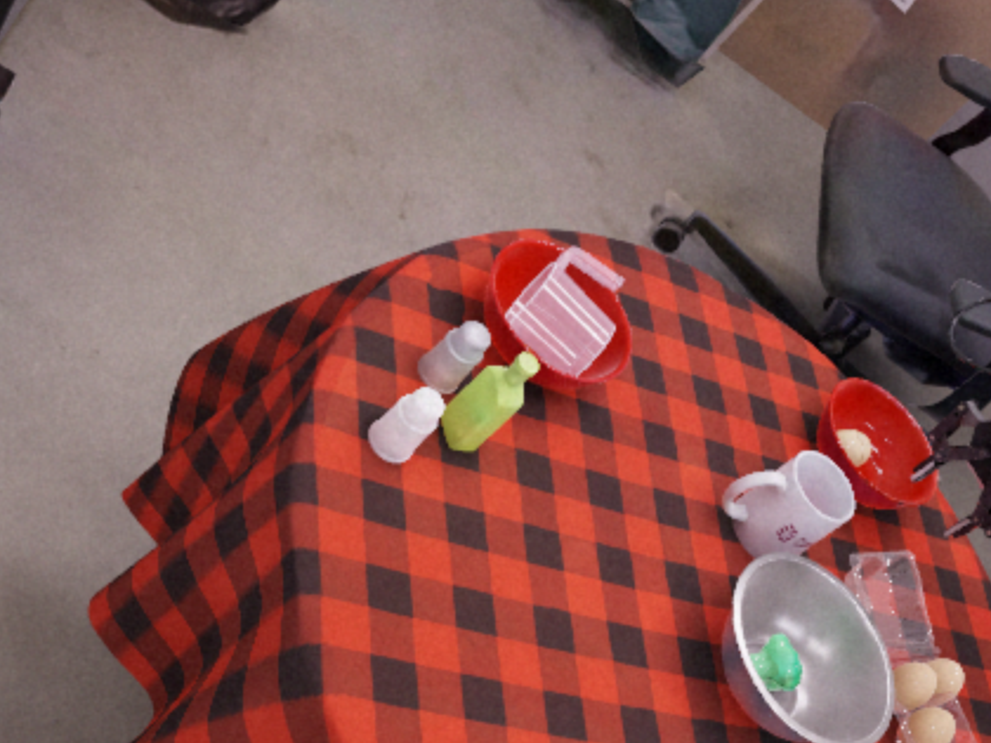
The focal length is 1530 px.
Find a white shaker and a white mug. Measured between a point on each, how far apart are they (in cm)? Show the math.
White shaker: at (385, 439), depth ≈ 129.4 cm
White mug: at (760, 517), depth ≈ 152.0 cm
Gap across the image ≈ 34.4 cm
Depth gap = 152.0 − 129.4 = 22.6 cm
Straight-line distance = √(gap across the image² + depth gap²) = √(34.4² + 22.6²) = 41.2 cm
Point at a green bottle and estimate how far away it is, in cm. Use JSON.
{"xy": [494, 402], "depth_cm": 131.1}
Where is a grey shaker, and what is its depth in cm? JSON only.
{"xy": [435, 369], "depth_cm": 137.1}
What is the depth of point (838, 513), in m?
1.54
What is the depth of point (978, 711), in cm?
164.6
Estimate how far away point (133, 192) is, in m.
2.27
